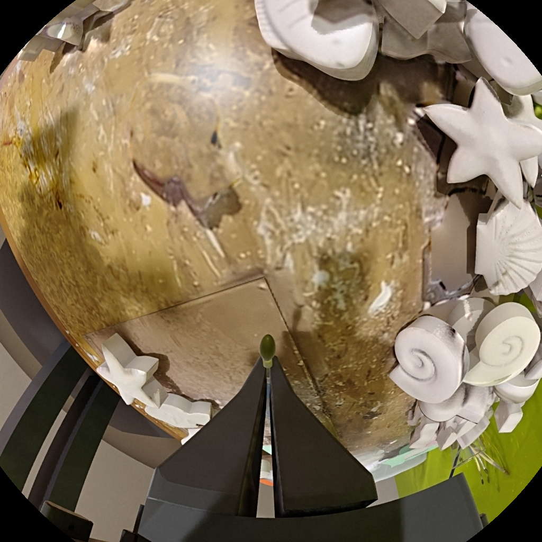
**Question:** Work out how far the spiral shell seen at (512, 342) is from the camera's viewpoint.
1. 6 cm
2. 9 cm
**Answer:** 2.

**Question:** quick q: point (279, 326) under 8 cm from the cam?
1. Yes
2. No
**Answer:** 2.

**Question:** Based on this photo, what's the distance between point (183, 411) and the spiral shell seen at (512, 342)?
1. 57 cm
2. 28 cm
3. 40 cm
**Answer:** 2.

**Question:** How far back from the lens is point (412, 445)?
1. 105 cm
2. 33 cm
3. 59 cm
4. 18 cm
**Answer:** 4.

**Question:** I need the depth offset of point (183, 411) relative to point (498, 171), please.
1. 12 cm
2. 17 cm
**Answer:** 1.

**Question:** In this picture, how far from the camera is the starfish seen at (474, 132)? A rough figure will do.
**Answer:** 6 cm

